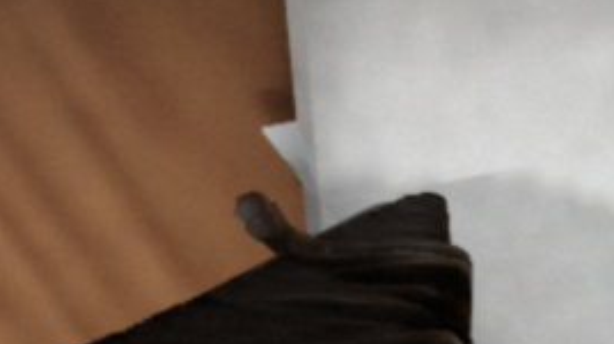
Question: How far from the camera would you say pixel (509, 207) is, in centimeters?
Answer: 10.8 cm

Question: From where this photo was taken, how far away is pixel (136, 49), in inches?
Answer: 4.2 in

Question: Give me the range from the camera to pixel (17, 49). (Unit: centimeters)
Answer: 10.7 cm

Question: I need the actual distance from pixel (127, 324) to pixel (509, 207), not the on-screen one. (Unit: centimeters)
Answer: 3.3 cm

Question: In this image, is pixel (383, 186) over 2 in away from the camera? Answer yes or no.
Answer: yes

